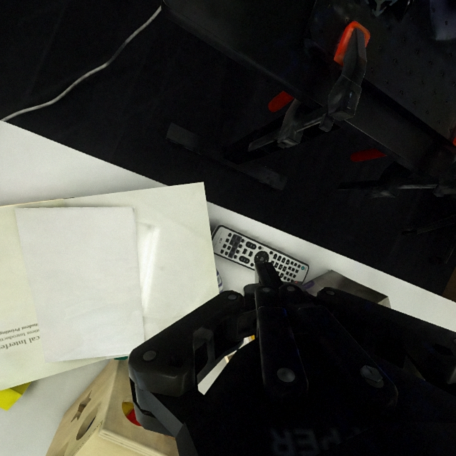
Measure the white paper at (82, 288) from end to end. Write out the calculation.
Real size ≈ 21.5 cm
Opposite edges: (74, 207), (90, 357)
Size in pixels = √((90 - 74)² + (357 - 207)²) = 151 px
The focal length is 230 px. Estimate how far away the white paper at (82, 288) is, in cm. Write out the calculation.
Depth = focal length × real size / size in pixels = 230 × 21.5 / 151 = 32.7 cm
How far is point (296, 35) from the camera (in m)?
0.24
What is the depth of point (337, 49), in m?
0.24
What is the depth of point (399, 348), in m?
0.10
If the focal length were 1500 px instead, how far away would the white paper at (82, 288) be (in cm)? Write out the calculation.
Depth = focal length × real size / size in pixels = 1500 × 21.5 / 151 = 213.6 cm
